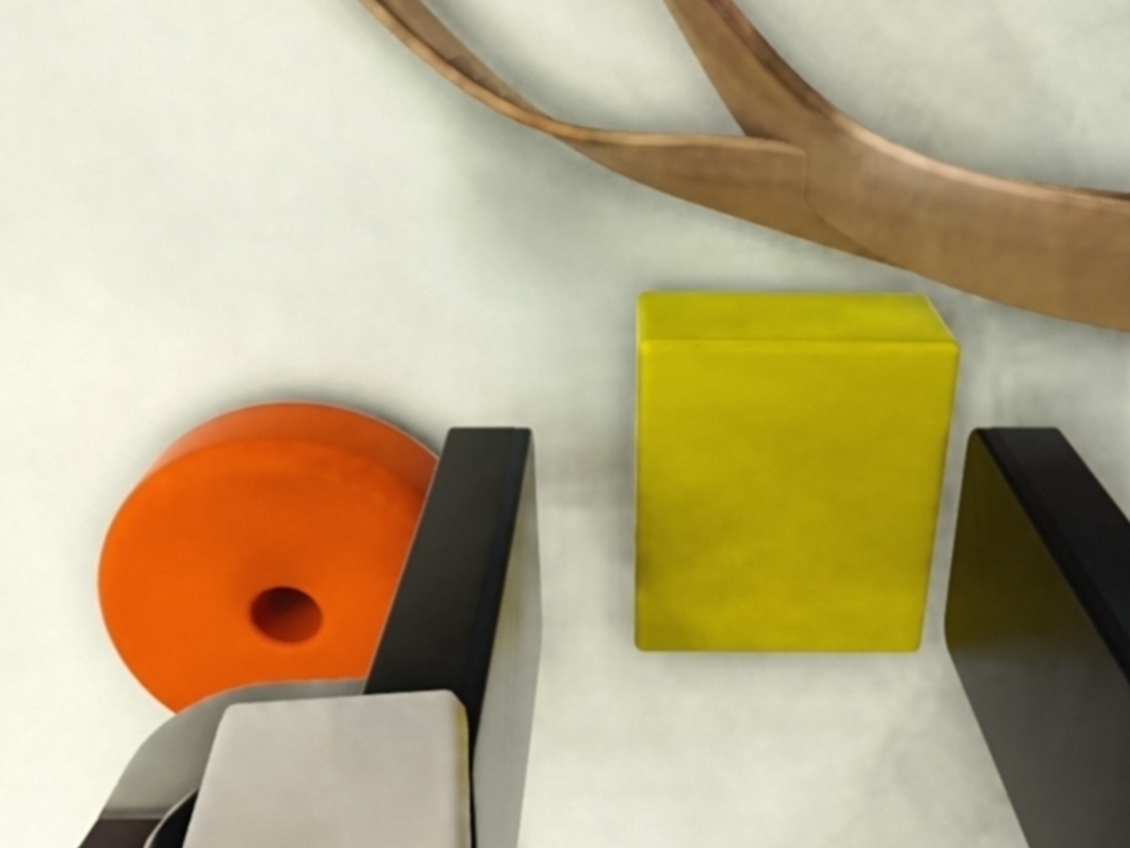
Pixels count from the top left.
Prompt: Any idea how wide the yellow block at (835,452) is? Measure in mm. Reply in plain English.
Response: A grasp on the yellow block at (835,452) requires a jaw opening of about 27 millimetres.

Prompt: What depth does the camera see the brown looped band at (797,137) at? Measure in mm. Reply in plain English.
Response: In this image, the depth of the brown looped band at (797,137) is roughly 83 millimetres.

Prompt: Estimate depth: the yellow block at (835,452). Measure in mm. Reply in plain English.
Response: Seen from the camera, the yellow block at (835,452) lies at a depth of 96 millimetres.

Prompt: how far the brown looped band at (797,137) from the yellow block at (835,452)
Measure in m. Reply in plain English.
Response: The distance from the brown looped band at (797,137) to the yellow block at (835,452) is 0.029 metres.

